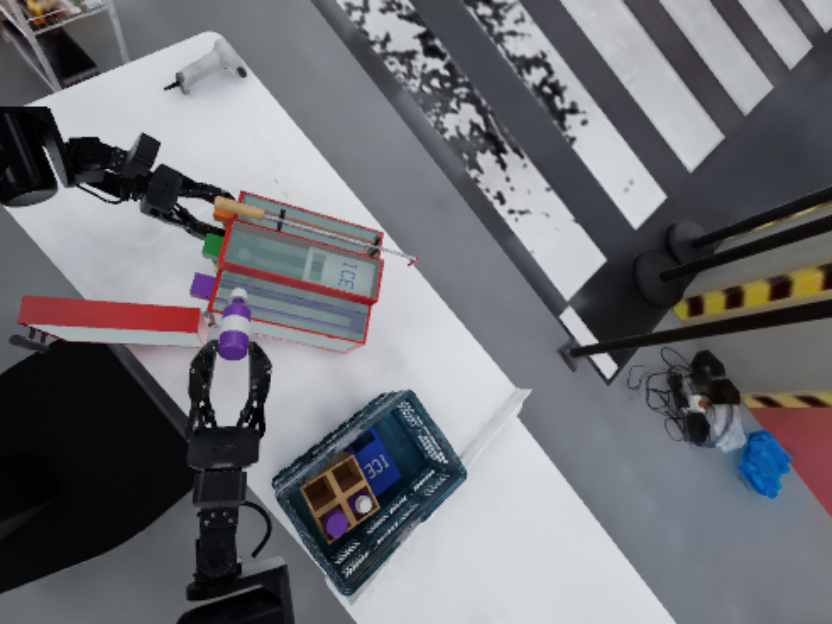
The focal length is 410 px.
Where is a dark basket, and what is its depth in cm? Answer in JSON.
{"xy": [303, 470], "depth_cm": 71.1}
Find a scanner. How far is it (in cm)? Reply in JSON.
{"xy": [205, 66], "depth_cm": 91.1}
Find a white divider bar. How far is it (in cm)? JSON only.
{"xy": [521, 393], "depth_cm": 101.7}
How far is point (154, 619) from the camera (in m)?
1.313
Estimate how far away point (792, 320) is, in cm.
121.9
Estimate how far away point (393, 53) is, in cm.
212.0
